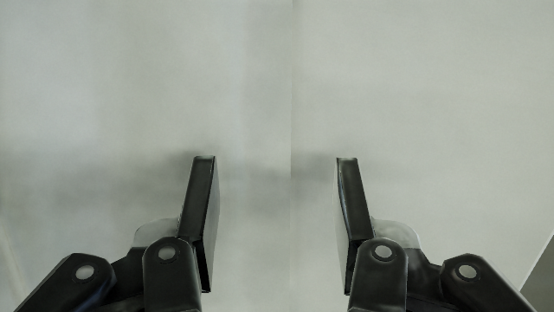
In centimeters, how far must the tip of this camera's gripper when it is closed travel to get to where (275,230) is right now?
3.1

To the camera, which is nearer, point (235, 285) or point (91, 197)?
point (91, 197)

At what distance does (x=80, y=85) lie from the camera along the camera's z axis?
0.17m

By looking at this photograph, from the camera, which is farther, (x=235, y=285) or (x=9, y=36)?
(x=235, y=285)

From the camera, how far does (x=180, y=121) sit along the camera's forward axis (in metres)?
0.17

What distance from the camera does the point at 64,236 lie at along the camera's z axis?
19.7 centimetres

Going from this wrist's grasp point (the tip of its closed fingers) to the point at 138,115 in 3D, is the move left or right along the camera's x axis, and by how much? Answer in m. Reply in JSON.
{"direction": "left", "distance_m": 0.043}

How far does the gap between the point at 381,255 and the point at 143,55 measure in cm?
8.9

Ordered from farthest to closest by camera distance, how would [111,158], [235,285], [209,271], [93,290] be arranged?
[235,285] → [111,158] → [209,271] → [93,290]

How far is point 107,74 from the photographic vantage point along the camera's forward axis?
0.17 m

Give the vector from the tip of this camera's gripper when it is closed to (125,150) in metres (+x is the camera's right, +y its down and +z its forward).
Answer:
(-0.049, -0.009, 0.004)

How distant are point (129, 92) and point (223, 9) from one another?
4.0cm

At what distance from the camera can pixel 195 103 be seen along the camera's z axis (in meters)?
0.17

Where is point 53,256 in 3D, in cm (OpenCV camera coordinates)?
(-8.2, 3.7, 20.2)

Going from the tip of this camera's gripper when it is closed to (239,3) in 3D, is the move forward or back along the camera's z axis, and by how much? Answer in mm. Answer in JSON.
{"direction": "back", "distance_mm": 24}

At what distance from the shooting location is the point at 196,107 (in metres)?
0.17

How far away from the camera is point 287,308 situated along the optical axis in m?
0.23

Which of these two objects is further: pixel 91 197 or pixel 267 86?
pixel 91 197

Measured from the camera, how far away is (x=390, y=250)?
13.2 cm

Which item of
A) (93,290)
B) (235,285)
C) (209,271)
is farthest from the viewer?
(235,285)

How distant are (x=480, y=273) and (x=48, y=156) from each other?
0.13 metres

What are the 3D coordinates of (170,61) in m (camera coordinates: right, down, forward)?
(-0.032, -0.028, 0.162)

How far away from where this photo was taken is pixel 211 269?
15.6cm

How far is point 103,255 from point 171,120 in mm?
67

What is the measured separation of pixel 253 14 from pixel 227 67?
18 millimetres

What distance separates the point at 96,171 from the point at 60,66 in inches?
1.54

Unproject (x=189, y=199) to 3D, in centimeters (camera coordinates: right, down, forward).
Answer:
(-2.4, 1.2, 15.1)
